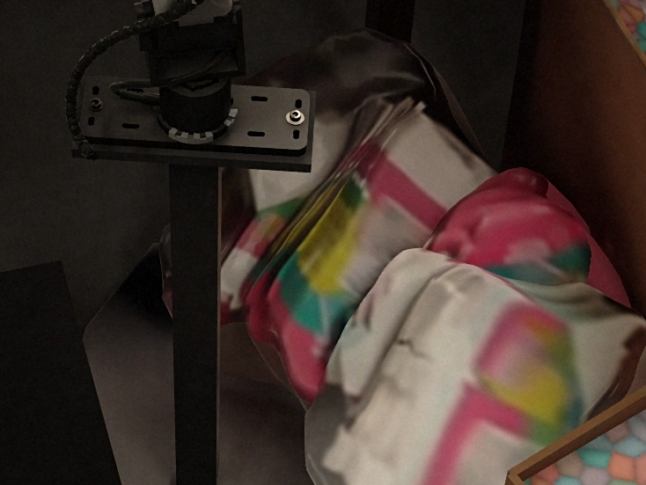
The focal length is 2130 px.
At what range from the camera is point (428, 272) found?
2313 millimetres

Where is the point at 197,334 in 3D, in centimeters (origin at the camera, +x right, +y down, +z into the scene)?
(-12.5, 9.1, 211.7)

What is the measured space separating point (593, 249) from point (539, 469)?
512 mm

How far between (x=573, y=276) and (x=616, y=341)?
3.42 inches

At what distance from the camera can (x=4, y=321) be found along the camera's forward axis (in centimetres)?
206.7

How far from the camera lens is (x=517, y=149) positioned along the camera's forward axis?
2.598 m

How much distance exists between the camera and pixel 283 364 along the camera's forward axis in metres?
2.297

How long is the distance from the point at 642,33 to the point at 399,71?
1.055 feet

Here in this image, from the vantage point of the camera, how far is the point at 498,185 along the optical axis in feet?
7.843

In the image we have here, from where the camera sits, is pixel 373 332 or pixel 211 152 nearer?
pixel 211 152

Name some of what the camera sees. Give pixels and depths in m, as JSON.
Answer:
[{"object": "pink packaging", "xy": [545, 227], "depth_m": 2.356}]

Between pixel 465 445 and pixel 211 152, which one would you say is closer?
pixel 211 152

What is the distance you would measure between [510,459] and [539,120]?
1.460 ft

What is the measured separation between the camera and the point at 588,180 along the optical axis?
242.3 cm

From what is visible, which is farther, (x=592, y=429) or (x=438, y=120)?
(x=438, y=120)

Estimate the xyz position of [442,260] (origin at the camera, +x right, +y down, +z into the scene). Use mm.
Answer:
(130, 20, 2323)

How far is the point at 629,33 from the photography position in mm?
2203

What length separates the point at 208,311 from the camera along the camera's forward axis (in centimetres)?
208.3
